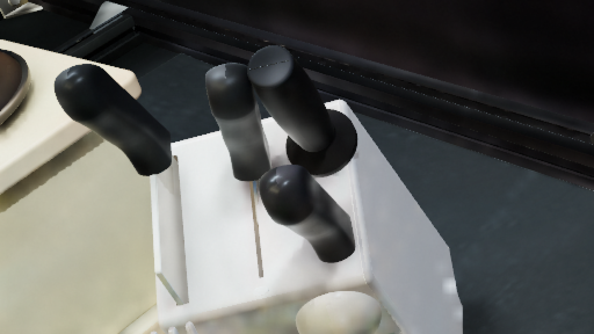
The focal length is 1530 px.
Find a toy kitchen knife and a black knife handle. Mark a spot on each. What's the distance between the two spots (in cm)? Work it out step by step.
Toy kitchen knife: pixel (240, 115), depth ~ 44.5 cm
Black knife handle: pixel (330, 233), depth ~ 45.1 cm
Offset across the image ~ 4.3 cm
Depth offset = 45.1 - 44.5 = 0.6 cm
Distance = sqrt(offset across the image**2 + depth offset**2) = sqrt(4.3**2 + 0.6**2) = 4.3 cm
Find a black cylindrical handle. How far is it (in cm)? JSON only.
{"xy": [268, 67], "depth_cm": 44.0}
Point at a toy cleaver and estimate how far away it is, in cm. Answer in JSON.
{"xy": [122, 124], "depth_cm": 45.6}
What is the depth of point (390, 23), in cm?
75.4
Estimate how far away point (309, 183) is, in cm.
42.7
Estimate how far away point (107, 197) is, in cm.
63.8
